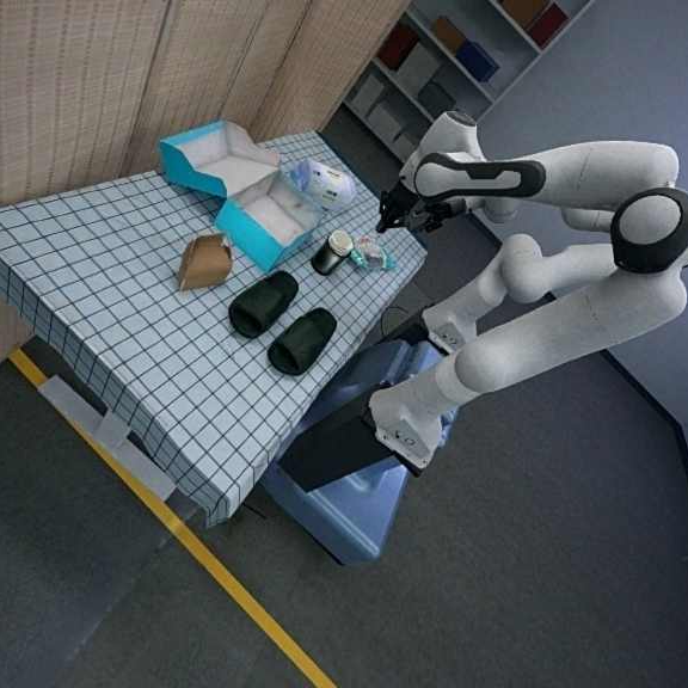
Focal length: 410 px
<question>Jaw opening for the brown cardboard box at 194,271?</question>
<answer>116 millimetres</answer>
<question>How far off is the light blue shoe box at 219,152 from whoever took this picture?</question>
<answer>1220 millimetres</answer>
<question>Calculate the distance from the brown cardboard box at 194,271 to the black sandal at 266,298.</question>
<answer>178 millimetres</answer>
